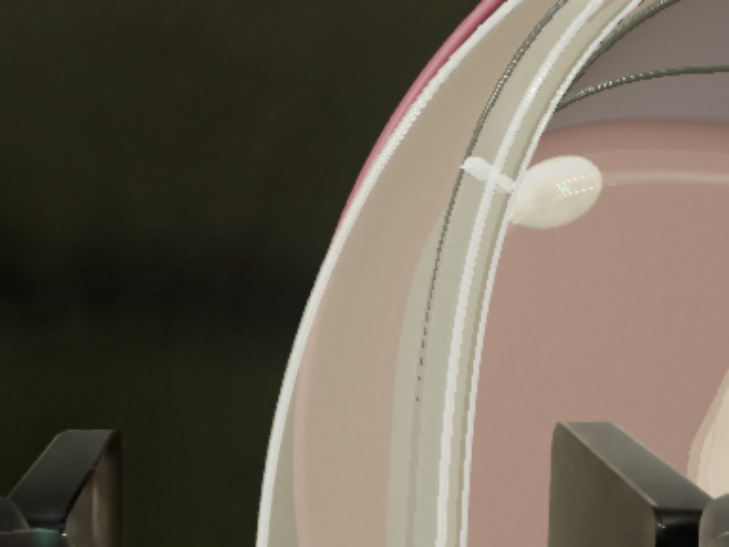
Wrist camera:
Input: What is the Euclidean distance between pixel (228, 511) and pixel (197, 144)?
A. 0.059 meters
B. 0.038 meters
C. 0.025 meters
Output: A
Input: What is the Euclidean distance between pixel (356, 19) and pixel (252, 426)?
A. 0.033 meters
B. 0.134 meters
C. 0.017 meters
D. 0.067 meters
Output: D
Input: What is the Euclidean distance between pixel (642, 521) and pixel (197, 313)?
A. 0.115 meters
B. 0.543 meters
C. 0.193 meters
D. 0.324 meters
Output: A
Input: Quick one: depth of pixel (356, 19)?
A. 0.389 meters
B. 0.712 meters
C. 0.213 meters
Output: C
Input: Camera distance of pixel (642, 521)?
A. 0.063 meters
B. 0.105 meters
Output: B
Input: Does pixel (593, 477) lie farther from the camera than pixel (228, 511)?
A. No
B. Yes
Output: A
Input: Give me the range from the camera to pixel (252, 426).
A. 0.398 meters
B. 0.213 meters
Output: B
